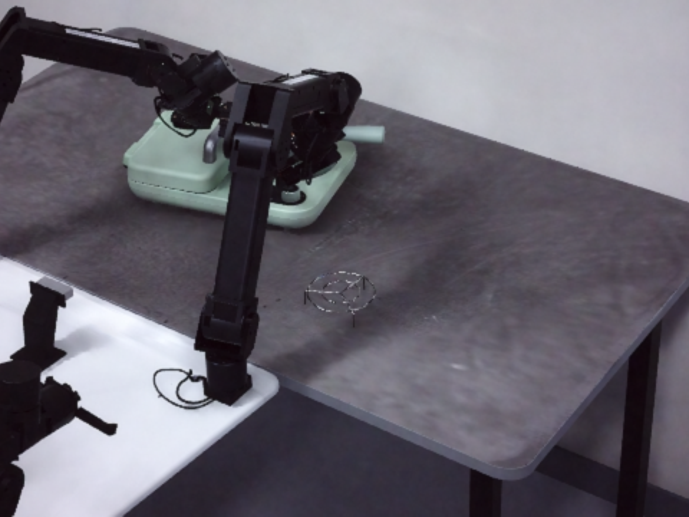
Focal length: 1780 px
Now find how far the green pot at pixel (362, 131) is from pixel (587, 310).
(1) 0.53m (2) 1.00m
1
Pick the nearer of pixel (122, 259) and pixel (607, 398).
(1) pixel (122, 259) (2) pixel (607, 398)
1
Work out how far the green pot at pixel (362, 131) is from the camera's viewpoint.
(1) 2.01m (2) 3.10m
2
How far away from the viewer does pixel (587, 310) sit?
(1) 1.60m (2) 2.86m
2
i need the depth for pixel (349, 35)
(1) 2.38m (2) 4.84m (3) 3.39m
3
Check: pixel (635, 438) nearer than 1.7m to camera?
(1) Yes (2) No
2
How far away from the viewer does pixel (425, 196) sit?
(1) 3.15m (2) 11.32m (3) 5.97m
1
